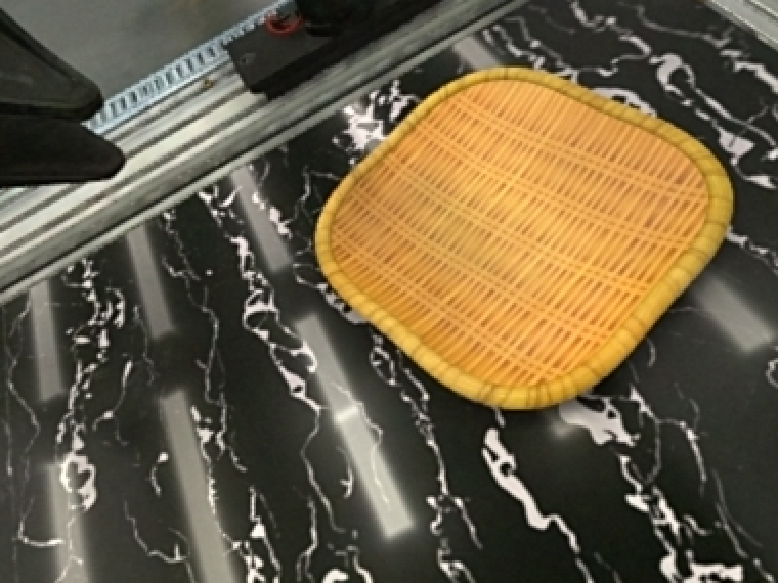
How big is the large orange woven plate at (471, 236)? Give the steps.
Physical size: about 20.0 cm
Edges: (408, 355), (627, 106)
Apparent size = sqrt((627 - 408)^2 + (355 - 106)^2) = 332 px
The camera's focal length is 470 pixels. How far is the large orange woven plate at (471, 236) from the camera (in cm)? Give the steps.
Distance = focal length * physical size / apparent size = 470 * 20.0 / 332 = 28.3 cm
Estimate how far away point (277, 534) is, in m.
0.262
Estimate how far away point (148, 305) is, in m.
0.351
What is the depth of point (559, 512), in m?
0.231
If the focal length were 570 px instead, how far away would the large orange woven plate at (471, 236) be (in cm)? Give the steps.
Distance = focal length * physical size / apparent size = 570 * 20.0 / 332 = 34.3 cm
